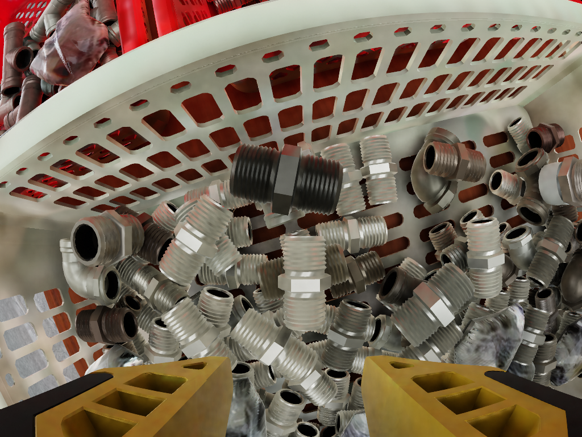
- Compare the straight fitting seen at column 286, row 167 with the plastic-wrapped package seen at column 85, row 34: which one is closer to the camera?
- The straight fitting is closer.
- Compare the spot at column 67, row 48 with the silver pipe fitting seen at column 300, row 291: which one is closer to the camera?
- The silver pipe fitting seen at column 300, row 291 is closer.
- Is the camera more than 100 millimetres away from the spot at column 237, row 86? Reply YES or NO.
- YES
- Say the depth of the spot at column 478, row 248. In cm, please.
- 13.3 centimetres or so.
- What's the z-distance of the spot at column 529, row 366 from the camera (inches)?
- 5.1 inches or so.
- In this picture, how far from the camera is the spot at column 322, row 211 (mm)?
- 130 millimetres.
